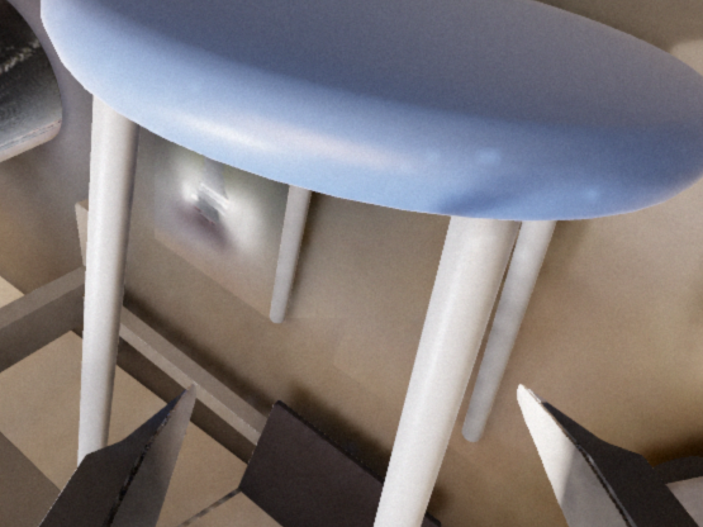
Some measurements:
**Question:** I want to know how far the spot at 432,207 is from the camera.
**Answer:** 14.0 cm.

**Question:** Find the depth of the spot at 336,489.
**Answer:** 68.4 cm.

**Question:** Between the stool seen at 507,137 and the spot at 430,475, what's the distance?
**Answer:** 16.4 cm.

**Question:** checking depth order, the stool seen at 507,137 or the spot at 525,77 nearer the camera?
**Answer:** The stool seen at 507,137.

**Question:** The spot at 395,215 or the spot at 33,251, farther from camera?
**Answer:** The spot at 33,251.

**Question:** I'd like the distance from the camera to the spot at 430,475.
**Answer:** 22.6 cm.

